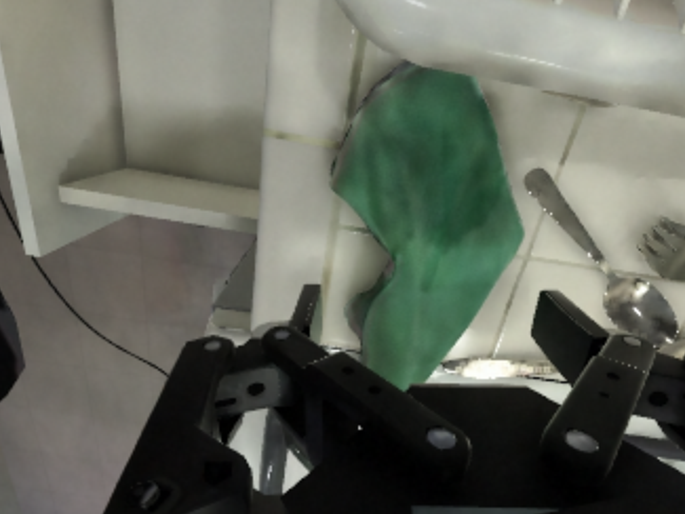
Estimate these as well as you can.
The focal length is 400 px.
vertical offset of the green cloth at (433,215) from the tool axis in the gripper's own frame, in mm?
up: 27 millimetres
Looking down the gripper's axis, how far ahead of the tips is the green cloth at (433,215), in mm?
around 29 millimetres
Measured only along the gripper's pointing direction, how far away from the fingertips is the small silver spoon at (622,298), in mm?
around 61 millimetres
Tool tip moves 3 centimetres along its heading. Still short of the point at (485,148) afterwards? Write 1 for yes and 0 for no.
1
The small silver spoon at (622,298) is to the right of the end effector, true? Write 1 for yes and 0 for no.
1
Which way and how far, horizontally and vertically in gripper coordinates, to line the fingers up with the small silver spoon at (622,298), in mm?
right: 131 millimetres / down: 30 millimetres
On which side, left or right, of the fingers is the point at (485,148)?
right
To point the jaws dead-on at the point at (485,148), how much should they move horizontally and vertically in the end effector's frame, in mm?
right: 34 millimetres / up: 54 millimetres
